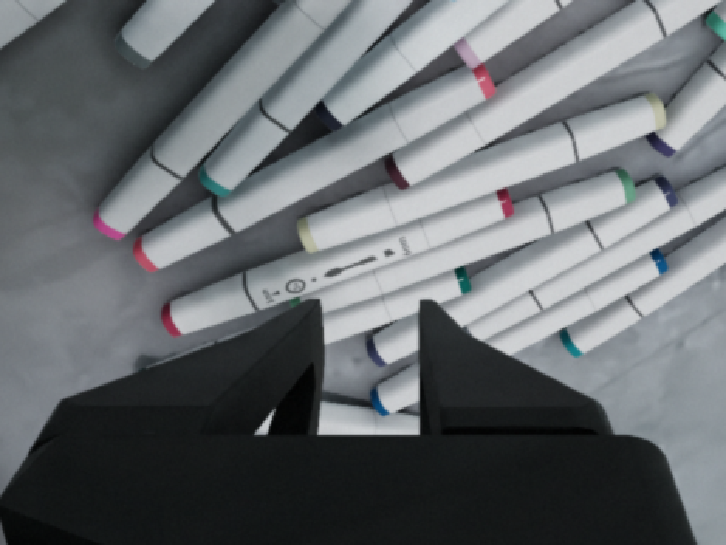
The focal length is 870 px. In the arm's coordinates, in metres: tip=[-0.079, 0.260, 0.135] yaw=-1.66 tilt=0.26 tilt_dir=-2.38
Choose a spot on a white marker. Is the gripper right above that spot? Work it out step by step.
White marker: at (279, 192)
Going straight down, the gripper lands at: (306, 27)
Offset right in the image ~ -0.016 m
Offset up in the image ~ -0.064 m
Image right, in the arm's axes = (cos(yaw), sin(yaw)) = (cos(-1.66), sin(-1.66)) = (-0.089, -0.996)
Image up, in the arm's axes = (-sin(yaw), cos(yaw)) = (0.996, -0.089)
Move = offset right * image right + offset up * image up = -0.016 * (-0.089, -0.996) + (-0.064) * (0.996, -0.089) = (-0.062, 0.022) m
Target = tip + move = (-0.079, 0.260) + (-0.062, 0.022) = (-0.141, 0.282) m
Distance to move = sqrt((-0.062)**2 + 0.022**2) = 0.066 m
Lined up (within 0.02 m)? 0.066 >= 0.02, so no
